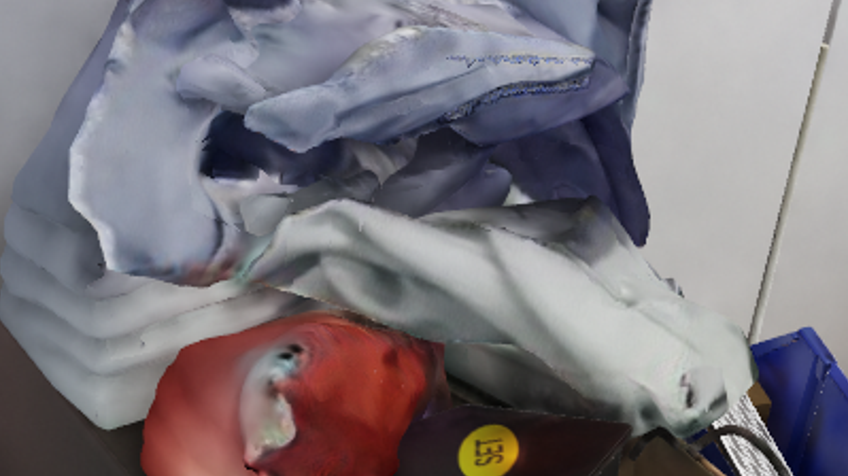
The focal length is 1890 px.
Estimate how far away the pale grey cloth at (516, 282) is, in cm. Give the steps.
Physical span ≈ 27.5 cm
Edges: (338, 198), (745, 391)
Span in pixels = √((745 − 338)² + (391 − 198)²) = 450 px
Depth = focal length × physical span ÷ span in pixels = 1890 × 27.5 ÷ 450 = 115.5 cm
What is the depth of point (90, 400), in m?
1.106
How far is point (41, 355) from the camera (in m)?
1.148
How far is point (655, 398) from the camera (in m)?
1.125
